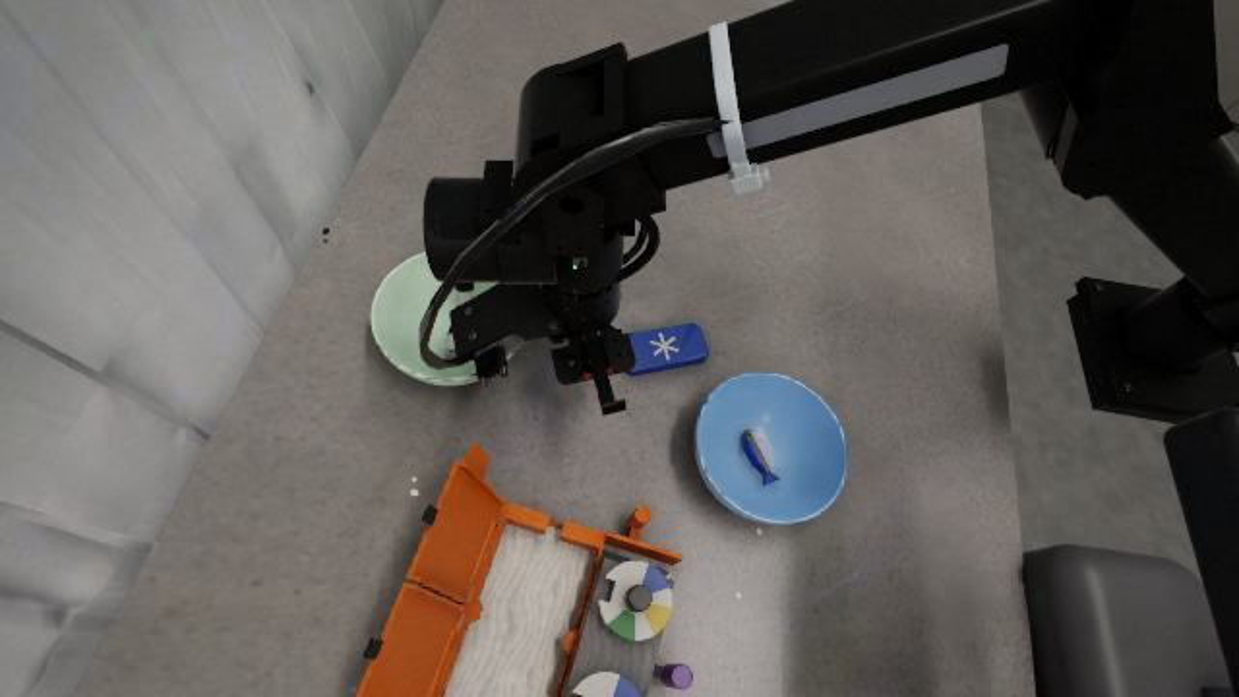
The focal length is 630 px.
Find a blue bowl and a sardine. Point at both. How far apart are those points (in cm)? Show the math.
Blue bowl: pixel (792, 430), depth ≈ 56.7 cm
Sardine: pixel (761, 461), depth ≈ 54.5 cm
Gap across the image ≈ 4.1 cm
Depth gap = 56.7 − 54.5 = 2.2 cm
Total distance = √(gap across the image² + depth gap²) = √(4.1² + 2.2²) = 4.7 cm
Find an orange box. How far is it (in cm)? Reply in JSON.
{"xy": [473, 535], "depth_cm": 42.6}
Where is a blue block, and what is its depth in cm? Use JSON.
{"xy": [666, 357], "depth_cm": 58.3}
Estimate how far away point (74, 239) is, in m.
0.360
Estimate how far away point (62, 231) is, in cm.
35.1
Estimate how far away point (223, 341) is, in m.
0.525
